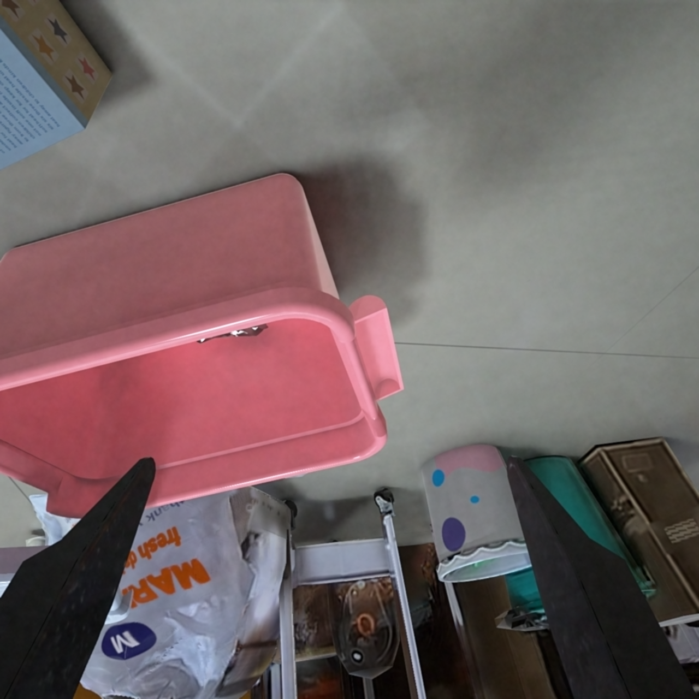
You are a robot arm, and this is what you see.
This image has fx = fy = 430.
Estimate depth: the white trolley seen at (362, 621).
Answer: Roughly 72.3 cm
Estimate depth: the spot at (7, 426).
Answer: Roughly 30.5 cm
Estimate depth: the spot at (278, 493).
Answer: Roughly 79.7 cm
